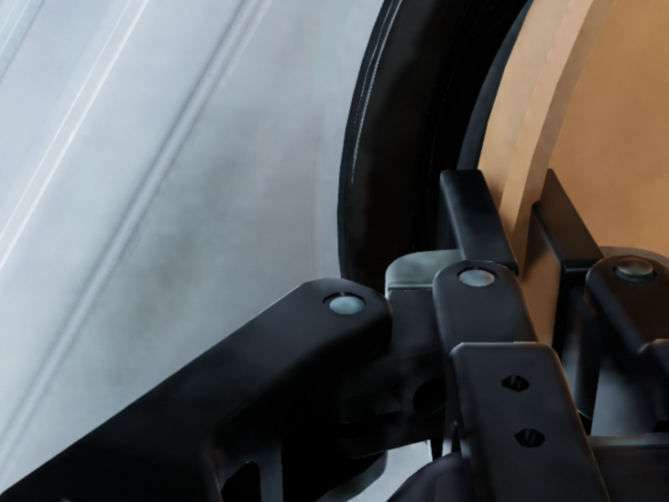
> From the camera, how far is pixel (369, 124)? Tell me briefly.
Close to 19.8 cm.
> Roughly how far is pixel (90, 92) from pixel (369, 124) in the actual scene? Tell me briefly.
~6.1 cm
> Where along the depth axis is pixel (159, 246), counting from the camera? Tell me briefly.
Its depth is about 18.5 cm.
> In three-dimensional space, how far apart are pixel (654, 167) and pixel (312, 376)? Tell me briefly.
Around 14.0 cm.
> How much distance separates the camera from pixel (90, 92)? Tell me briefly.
It's about 16.1 cm away.
